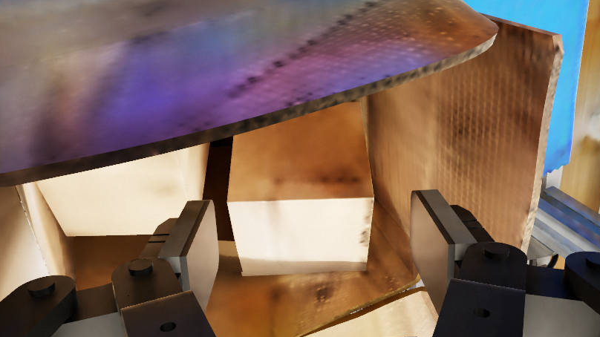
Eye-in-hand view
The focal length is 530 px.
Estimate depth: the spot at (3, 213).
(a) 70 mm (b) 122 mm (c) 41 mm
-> b
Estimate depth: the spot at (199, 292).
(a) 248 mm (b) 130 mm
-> b
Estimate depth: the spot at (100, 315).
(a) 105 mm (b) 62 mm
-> a
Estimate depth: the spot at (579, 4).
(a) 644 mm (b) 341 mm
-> b
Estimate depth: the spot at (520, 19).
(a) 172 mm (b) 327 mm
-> b
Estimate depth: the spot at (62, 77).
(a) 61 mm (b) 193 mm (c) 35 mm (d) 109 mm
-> d
